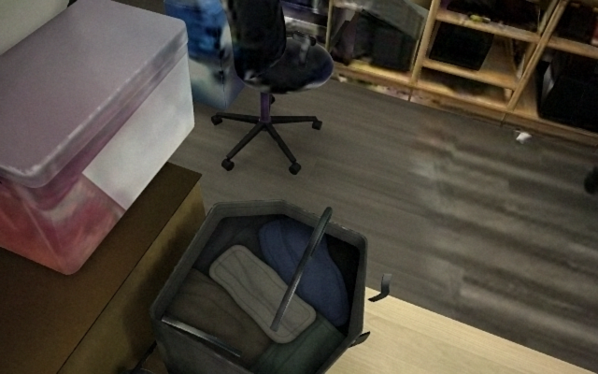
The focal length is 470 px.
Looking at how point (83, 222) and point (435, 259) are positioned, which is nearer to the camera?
point (83, 222)

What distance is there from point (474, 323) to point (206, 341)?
160.7cm

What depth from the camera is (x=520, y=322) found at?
212.6cm

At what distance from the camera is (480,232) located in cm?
243.0

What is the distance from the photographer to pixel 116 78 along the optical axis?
79.3cm

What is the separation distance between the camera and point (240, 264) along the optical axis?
972mm

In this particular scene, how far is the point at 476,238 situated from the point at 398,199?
44.3cm

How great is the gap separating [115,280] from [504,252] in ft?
6.650

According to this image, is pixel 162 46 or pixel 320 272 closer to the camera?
pixel 162 46

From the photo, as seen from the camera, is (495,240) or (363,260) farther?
(495,240)

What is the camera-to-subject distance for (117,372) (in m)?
0.983

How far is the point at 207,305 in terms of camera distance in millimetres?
910

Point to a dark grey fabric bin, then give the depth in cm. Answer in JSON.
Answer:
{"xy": [309, 294], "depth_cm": 94.3}

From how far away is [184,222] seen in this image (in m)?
1.057

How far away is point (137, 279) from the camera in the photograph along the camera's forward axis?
93.6 cm

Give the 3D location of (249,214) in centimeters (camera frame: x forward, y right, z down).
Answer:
(105.3, -11.0, 6.2)

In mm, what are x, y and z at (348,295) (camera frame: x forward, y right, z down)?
(950, 99, 220)

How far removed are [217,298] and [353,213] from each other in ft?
5.320
